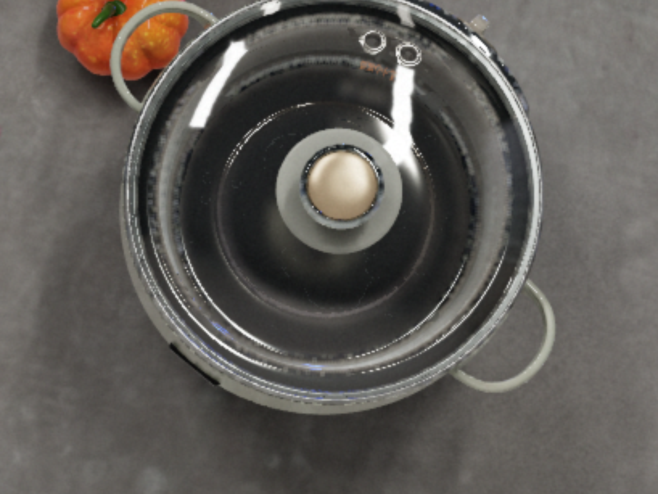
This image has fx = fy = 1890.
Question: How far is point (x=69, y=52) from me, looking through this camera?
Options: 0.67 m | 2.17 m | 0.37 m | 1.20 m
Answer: 1.20 m

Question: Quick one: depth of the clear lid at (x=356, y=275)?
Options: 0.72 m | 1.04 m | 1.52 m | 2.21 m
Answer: 1.04 m

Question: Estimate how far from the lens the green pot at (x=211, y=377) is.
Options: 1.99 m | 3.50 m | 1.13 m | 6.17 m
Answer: 1.13 m

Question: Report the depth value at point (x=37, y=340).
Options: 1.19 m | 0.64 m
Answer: 1.19 m

